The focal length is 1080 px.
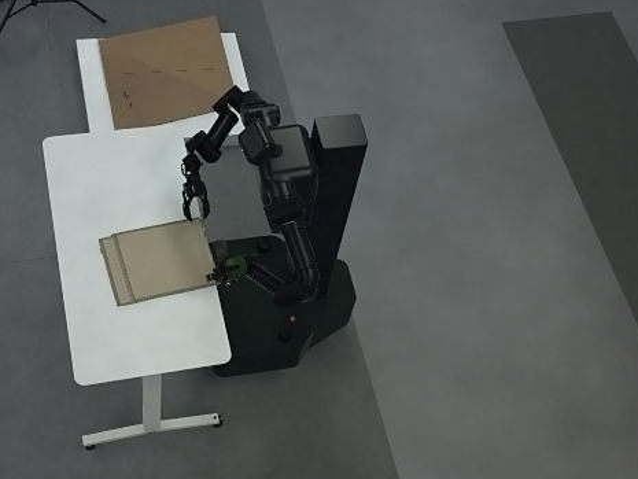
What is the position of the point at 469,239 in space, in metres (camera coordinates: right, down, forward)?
(0.785, 0.000, 5.588)

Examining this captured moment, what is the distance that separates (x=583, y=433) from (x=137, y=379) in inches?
82.76

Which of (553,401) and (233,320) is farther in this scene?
(553,401)

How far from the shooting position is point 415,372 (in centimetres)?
512.8

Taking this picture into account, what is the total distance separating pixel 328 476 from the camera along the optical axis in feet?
15.724

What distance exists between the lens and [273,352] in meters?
4.741

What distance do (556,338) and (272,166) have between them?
205.4 centimetres

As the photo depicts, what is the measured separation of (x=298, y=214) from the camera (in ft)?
12.877

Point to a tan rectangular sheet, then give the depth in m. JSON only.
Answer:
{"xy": [161, 260], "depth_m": 4.378}

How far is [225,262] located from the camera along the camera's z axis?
402.6 centimetres

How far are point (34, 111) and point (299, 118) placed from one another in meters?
1.407

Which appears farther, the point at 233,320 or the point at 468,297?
the point at 468,297

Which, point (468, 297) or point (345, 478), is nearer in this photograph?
point (345, 478)

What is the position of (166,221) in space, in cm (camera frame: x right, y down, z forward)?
(-63.4, -7.4, 449.0)

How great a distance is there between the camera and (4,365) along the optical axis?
4898mm

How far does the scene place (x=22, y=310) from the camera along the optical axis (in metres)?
5.059

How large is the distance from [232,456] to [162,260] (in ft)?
3.301

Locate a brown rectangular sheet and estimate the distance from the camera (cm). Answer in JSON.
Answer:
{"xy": [147, 84], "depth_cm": 575.8}

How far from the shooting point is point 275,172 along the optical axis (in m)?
3.965
